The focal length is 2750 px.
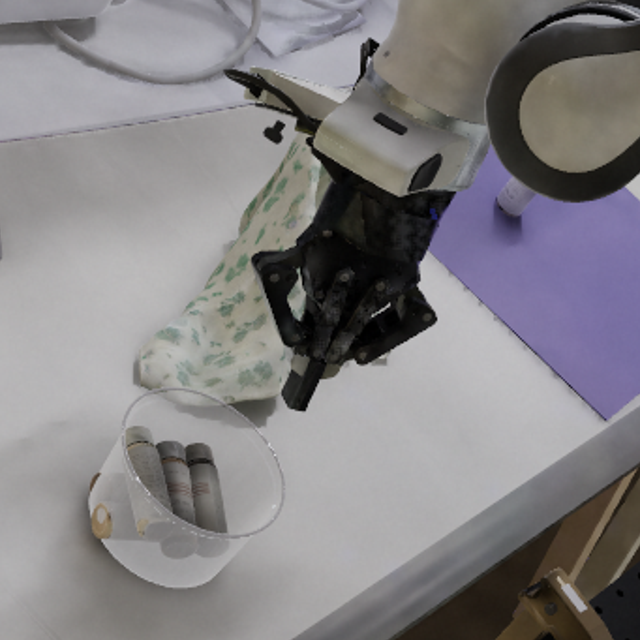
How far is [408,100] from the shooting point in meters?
1.636

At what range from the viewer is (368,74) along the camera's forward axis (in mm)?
1662

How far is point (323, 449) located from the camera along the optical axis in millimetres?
1905

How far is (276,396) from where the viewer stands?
1916mm

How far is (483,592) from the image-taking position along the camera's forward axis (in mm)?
3004

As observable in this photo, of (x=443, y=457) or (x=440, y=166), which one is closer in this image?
(x=440, y=166)

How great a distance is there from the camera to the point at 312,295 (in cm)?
171.1

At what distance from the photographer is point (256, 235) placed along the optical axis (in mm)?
1930

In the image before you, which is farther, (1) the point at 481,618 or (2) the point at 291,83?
(1) the point at 481,618

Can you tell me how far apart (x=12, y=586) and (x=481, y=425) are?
45.8 centimetres

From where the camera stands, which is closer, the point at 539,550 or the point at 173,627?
the point at 173,627

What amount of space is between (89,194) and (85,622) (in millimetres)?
383

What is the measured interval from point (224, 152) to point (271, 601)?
420mm

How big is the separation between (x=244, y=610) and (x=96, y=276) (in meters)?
0.278

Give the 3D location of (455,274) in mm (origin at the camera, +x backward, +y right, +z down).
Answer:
(-2106, 103, -34)

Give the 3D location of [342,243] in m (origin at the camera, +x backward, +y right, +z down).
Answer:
(-1.695, 0.014, -0.047)

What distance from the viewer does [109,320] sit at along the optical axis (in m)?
1.881
